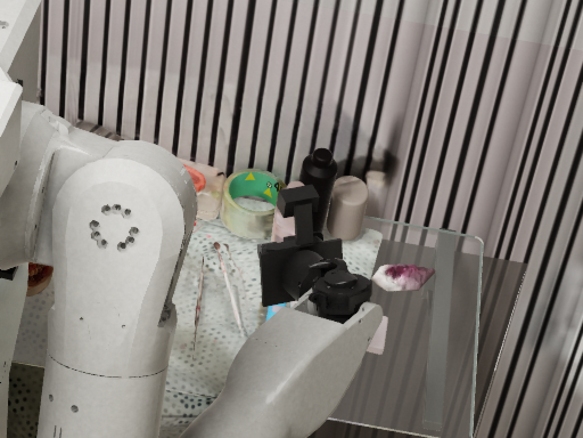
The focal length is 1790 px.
As for pixel 41,193 and the tape roll seen at 259,178, the farther away is the tape roll seen at 259,178.
As for pixel 505,392 and the wax spatula seen at 229,290, the farther away is pixel 505,392.
As for the tub seen at 341,204 and pixel 47,398, the farther away is the tub seen at 341,204.
